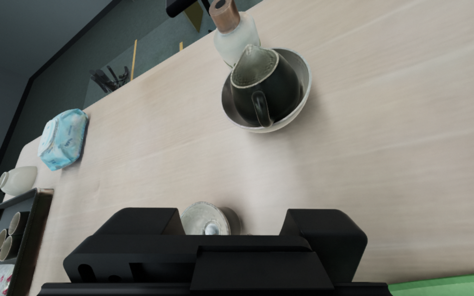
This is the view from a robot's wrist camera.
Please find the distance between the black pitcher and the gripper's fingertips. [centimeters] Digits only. 16.0
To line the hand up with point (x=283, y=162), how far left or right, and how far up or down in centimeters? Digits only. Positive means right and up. [+7.2, +4.1]
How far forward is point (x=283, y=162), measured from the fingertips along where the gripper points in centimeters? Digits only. 8.4
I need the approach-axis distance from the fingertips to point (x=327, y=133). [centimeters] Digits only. 8.4
